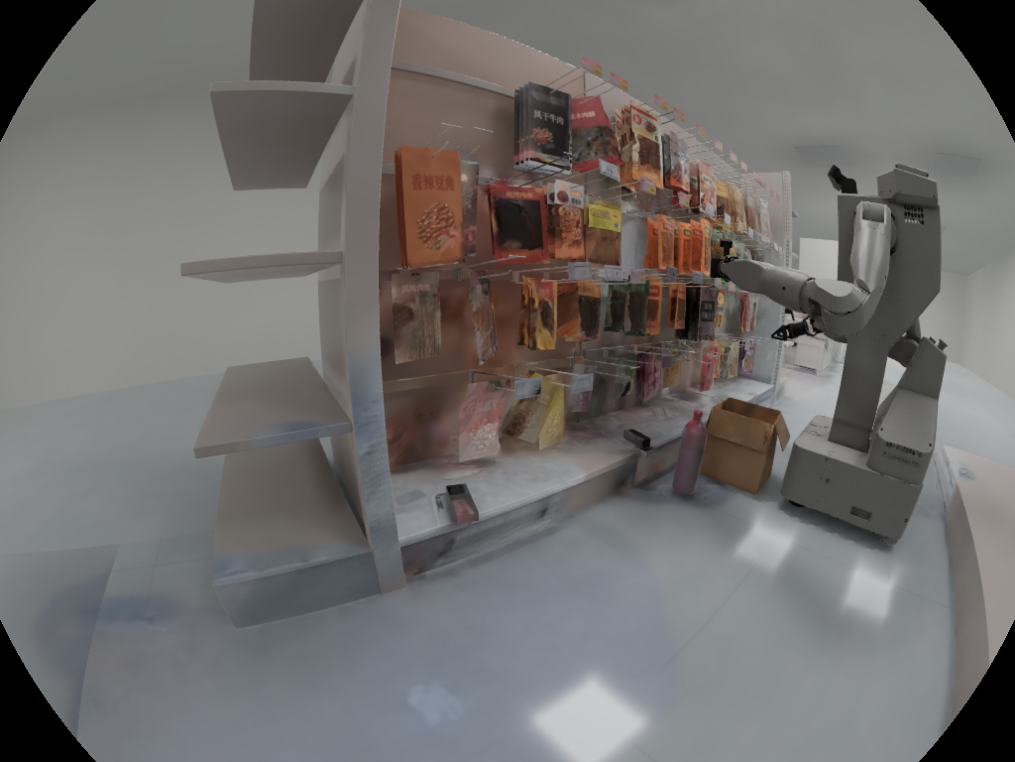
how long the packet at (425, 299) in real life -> 8 inches or so.
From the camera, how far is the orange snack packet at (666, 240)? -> Looks like 56 inches.
